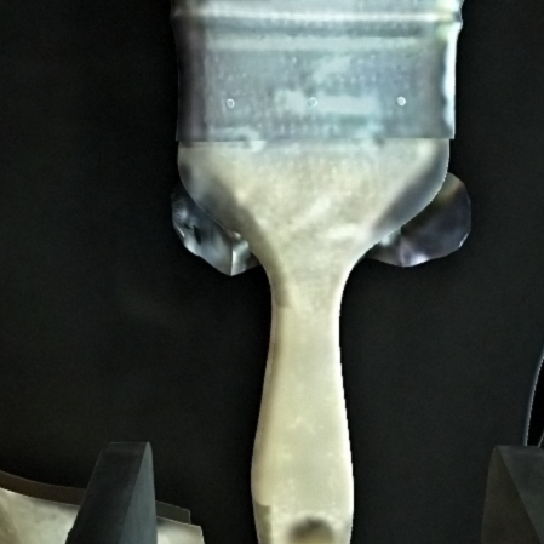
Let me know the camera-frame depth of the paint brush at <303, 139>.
17.0 centimeters
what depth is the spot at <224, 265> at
17.9 centimeters
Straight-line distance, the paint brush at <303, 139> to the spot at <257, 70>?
1.7 centimeters
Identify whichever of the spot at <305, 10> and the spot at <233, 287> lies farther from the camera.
the spot at <233, 287>
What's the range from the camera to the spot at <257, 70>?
16.3 centimeters
